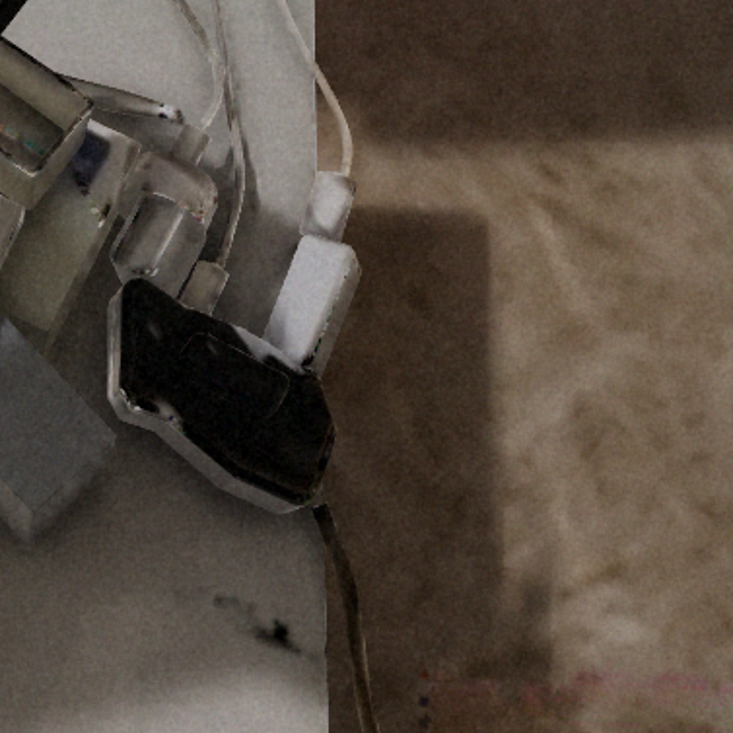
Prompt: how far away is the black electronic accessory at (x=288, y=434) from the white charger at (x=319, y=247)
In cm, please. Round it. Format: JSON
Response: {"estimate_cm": 7}

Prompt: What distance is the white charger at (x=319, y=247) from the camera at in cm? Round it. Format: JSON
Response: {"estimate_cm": 78}

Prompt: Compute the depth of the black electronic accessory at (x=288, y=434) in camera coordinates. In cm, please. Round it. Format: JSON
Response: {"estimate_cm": 77}

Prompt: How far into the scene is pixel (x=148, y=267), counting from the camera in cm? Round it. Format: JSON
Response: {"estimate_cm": 77}

